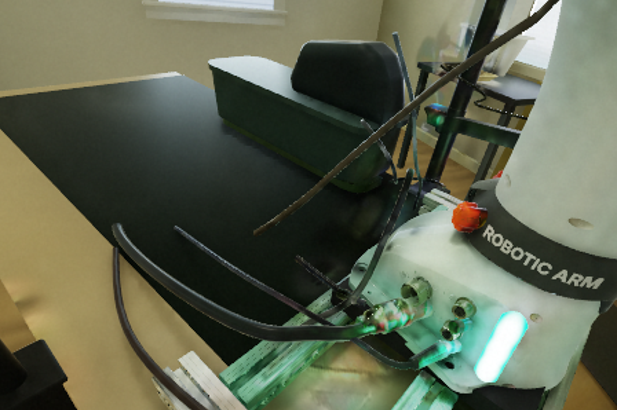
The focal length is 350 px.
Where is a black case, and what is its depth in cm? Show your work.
Pixel: (347, 74)
Opposite edges: (300, 51), (404, 93)
Size in the image = √((404 - 300)² + (93 - 51)²) = 112 px
True size ≈ 18.6 cm
Distance from the camera = focal length · true size / size in the image = 350 · 18.6 / 112 = 58.1 cm
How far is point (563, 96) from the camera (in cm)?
19.9
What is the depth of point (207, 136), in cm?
73.2
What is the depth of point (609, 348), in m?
1.422
